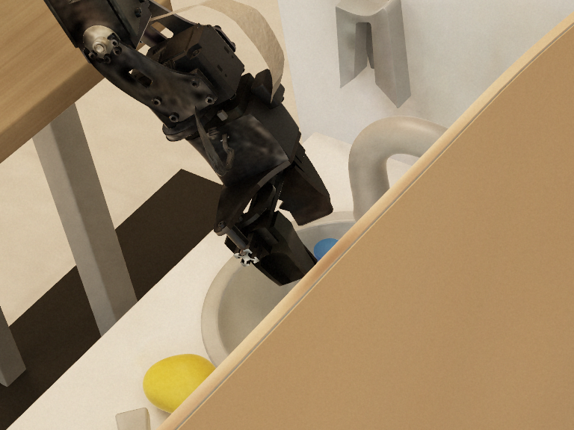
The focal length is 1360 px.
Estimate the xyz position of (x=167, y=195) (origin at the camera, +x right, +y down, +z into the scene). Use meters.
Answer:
(-0.145, -0.023, 1.651)

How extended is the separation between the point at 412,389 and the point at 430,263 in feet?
0.15

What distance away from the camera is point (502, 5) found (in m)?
0.74

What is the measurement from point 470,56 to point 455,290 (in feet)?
1.17

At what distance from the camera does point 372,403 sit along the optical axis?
422 millimetres

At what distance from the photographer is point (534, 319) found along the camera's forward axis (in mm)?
512

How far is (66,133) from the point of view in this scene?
3.469 feet

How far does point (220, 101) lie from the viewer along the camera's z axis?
26.95 inches

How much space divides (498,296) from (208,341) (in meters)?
0.33

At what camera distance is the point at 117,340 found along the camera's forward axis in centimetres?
79.7

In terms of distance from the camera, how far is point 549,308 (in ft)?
1.71

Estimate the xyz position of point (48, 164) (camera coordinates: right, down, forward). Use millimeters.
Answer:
(-189, -40, 1080)

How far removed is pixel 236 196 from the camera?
70.9 cm

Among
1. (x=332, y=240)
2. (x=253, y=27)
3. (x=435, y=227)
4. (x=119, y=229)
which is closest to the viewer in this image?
(x=435, y=227)

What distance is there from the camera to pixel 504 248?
46.6 cm

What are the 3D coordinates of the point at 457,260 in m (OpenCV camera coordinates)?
(0.055, 0.015, 0.438)

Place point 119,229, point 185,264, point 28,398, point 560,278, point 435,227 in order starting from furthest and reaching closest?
1. point 119,229
2. point 28,398
3. point 185,264
4. point 560,278
5. point 435,227

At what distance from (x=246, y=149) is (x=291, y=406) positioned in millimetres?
335

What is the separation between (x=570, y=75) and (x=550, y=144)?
0.03m

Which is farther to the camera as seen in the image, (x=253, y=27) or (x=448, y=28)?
(x=448, y=28)

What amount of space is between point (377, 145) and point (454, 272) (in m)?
0.23

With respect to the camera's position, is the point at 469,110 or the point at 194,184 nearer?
the point at 469,110
